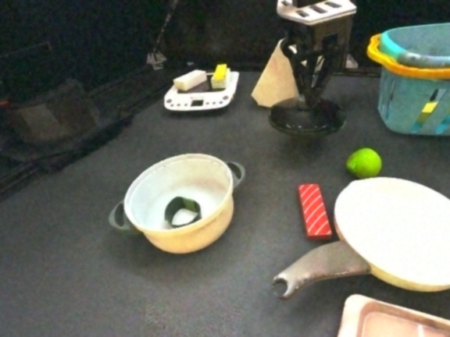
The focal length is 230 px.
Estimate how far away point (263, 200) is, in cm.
30.1
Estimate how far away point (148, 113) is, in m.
0.53
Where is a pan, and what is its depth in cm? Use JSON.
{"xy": [393, 239], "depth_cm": 24.1}
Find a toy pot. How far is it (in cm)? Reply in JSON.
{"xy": [208, 182], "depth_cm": 32.0}
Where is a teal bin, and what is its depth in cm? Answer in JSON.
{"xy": [412, 72], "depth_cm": 28.1}
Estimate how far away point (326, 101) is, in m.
0.36
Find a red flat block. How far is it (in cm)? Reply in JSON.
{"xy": [314, 226], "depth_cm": 25.3}
